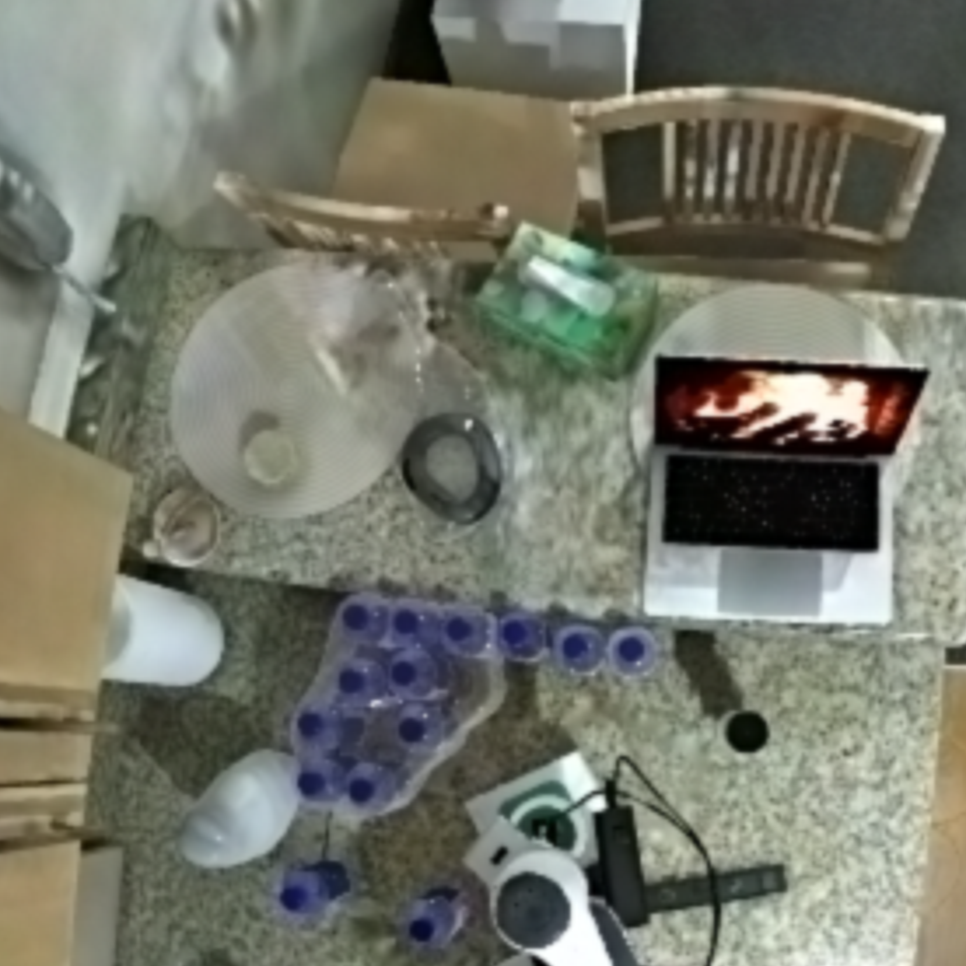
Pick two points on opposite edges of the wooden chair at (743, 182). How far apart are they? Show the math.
Actual size ≈ 50.9 cm
Edge pixels: (577, 168), (919, 198)
Apparent size = √((919 - 577)² + (198 - 168)²) = 343 px
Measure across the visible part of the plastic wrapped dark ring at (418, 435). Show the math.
Actual size ≈ 16.4 cm
Edge pixels: (368, 433), (475, 370)
Apparent size = √((475 - 368)² + (433 - 370)²) = 124 px
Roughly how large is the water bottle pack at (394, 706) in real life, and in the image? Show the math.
Actual size ≈ 23.3 cm
Edge pixels: (301, 696), (485, 717)
Apparent size = √((485 - 301)² + (717 - 696)²) = 185 px
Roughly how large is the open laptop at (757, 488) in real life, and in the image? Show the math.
Actual size ≈ 31.0 cm
Edge pixels: (651, 483), (892, 495)
Apparent size = √((892 - 651)² + (495 - 483)²) = 241 px
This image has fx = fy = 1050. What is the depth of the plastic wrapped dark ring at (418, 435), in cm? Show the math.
Distance from the camera = focal length × actual size / apparent size = 1050 × 16.4 / 124 = 138.9 cm
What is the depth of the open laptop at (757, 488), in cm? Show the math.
Distance from the camera = focal length × actual size / apparent size = 1050 × 31.0 / 241 = 135.1 cm
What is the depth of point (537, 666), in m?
1.392
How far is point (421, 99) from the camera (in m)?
1.876
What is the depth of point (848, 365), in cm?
113.4
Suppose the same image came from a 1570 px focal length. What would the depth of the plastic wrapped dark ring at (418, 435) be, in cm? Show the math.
Distance from the camera = focal length × actual size / apparent size = 1570 × 16.4 / 124 = 207.6 cm
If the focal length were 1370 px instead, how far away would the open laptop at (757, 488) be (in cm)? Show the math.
Distance from the camera = focal length × actual size / apparent size = 1370 × 31.0 / 241 = 176.2 cm
